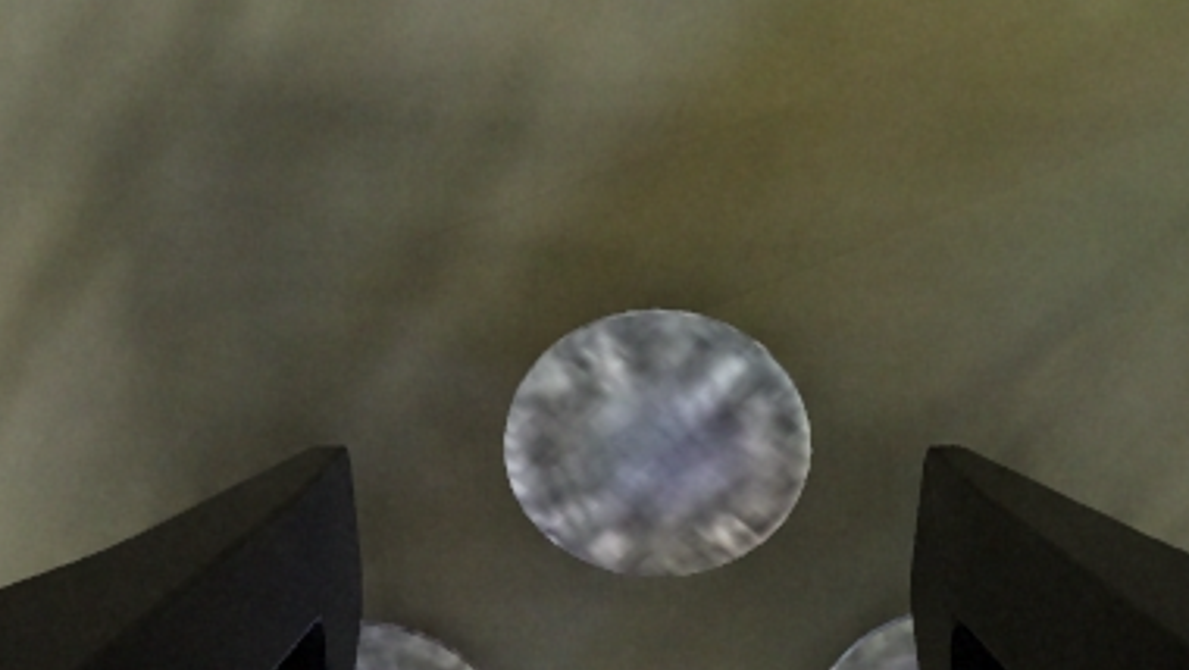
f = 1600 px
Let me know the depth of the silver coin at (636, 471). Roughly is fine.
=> Roughly 13 centimetres from the viewpoint.
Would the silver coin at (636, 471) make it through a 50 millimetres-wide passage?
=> Yes.
